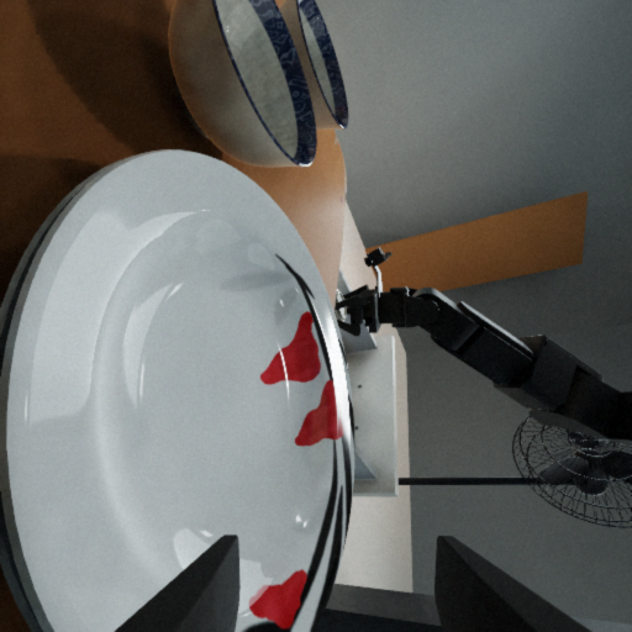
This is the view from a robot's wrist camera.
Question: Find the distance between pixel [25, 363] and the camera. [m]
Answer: 0.080 metres

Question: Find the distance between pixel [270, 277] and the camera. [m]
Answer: 0.229 metres

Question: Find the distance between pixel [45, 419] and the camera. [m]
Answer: 0.083 metres

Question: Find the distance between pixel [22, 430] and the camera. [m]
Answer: 0.077 metres

